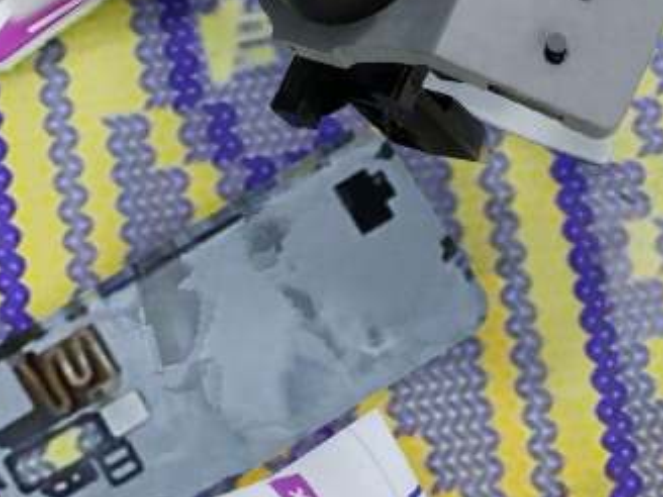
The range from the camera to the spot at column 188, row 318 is 103.8 cm.
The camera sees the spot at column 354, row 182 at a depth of 104.5 cm.
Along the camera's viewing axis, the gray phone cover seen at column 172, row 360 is 103.5 cm out.
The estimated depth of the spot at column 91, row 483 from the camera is 102.7 cm.
